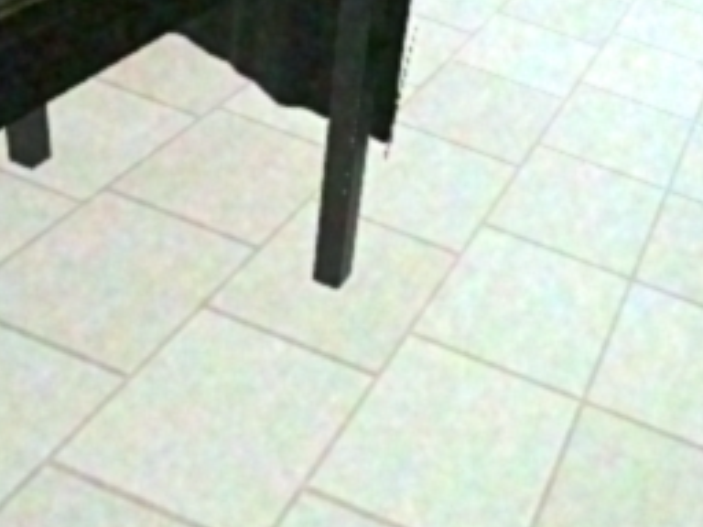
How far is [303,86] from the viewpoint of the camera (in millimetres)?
1612

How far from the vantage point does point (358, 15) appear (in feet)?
4.466

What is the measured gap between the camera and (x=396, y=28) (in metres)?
1.457

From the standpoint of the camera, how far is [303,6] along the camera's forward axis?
1511 mm

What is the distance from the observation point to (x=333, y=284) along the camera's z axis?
66.54 inches

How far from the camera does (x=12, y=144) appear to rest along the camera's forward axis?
185.9 cm
